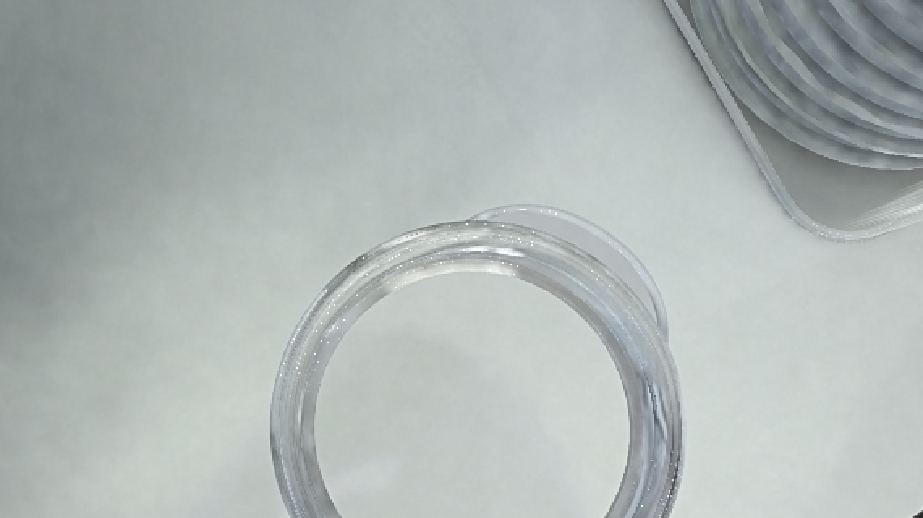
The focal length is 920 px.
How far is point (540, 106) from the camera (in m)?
0.201
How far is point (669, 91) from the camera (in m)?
0.203
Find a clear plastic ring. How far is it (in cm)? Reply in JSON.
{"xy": [538, 411], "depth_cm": 18.4}
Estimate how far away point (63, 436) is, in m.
0.192
